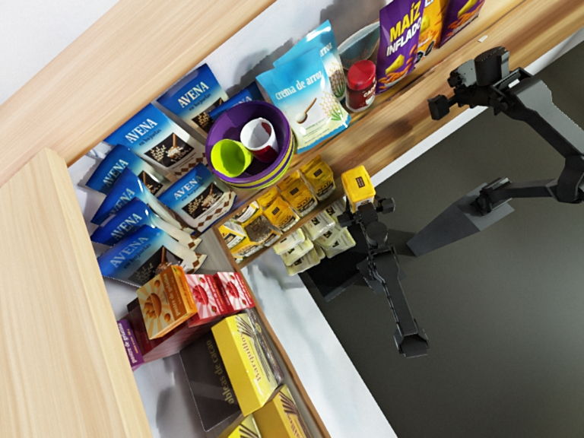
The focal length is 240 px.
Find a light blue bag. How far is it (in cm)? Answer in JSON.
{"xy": [301, 80], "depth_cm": 61.1}
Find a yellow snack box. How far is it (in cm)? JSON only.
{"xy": [230, 335], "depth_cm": 45.4}
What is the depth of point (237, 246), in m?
0.965
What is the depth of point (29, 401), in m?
0.258
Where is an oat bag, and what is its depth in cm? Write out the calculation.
Position in the image: (192, 110)
Endpoints: (181, 119), (214, 75)
Size in pixels = √((214 - 181)² + (119 - 75)²) = 55 px
True size ≈ 14.8 cm
Distance = focal length × true size / size in pixels = 240 × 14.8 / 55 = 64.6 cm
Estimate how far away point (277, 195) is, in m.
0.977
